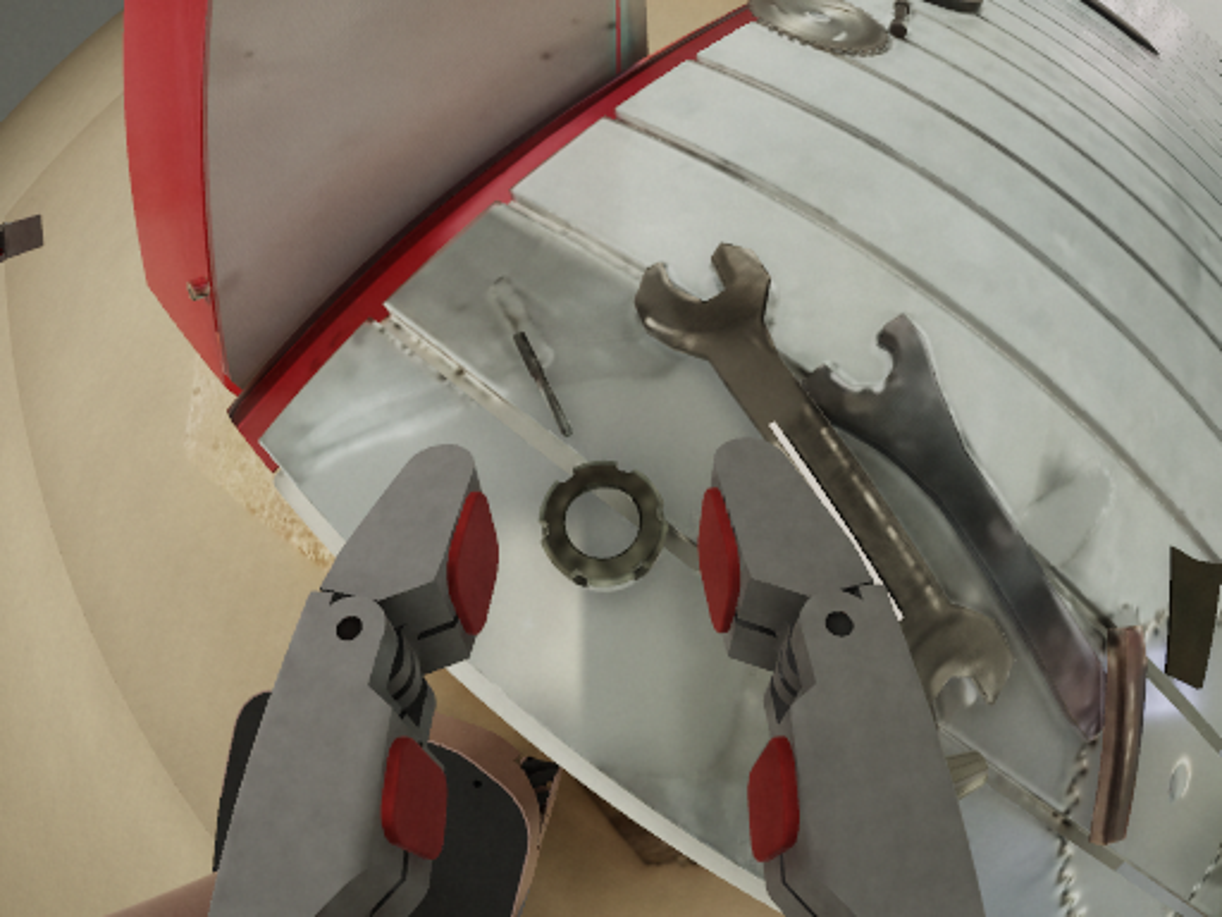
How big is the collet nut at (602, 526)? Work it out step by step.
Real size ≈ 4.3 cm
Edges: (558, 570), (649, 480)
Size in the image = √((649 - 558)² + (570 - 480)²) = 128 px
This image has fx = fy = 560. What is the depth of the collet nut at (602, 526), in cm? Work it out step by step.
Distance from the camera = focal length × real size / size in the image = 560 × 4.3 / 128 = 18.8 cm
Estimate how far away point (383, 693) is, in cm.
9.6
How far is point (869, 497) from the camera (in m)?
0.196
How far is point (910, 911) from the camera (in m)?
0.056
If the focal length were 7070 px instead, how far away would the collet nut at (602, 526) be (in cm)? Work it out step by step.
Distance from the camera = focal length × real size / size in the image = 7070 × 4.3 / 128 = 237.5 cm
